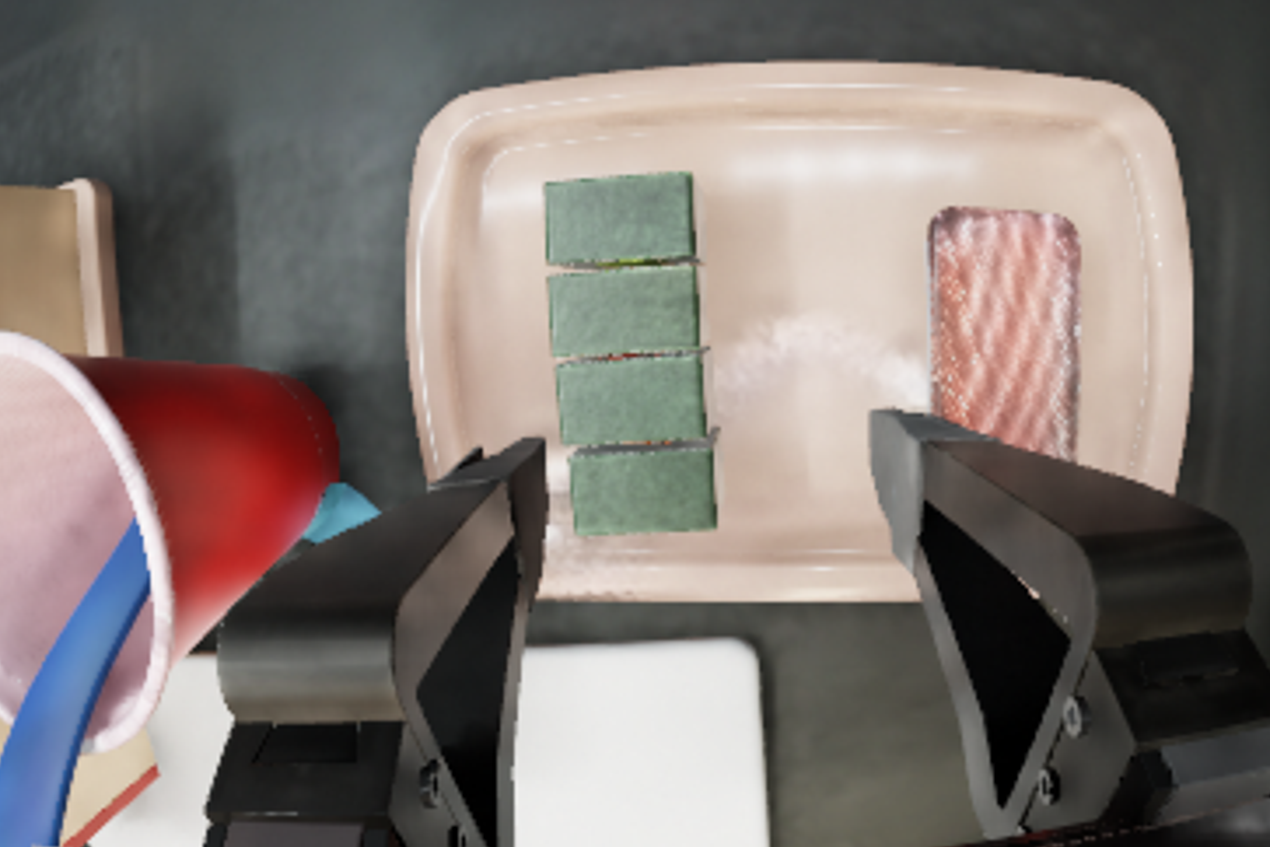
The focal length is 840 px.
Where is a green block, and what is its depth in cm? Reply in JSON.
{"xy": [635, 306], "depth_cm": 19.2}
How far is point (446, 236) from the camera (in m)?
0.218
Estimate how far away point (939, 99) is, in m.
0.192
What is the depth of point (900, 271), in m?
0.218
